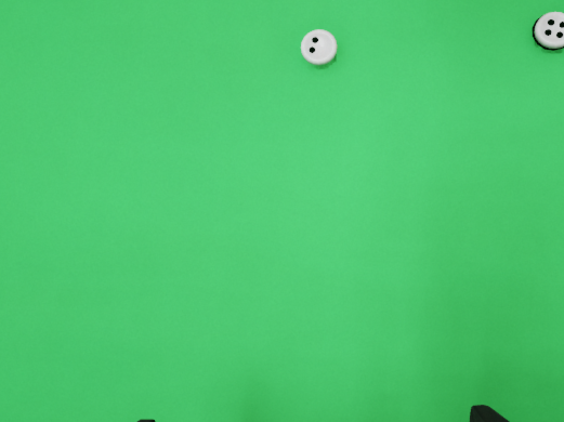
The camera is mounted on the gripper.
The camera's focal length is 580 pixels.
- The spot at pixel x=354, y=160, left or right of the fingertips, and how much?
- 12 mm right
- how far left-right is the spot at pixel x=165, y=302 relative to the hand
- 40 mm left
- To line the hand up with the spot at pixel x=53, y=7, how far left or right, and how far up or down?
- 74 mm left and 73 mm up
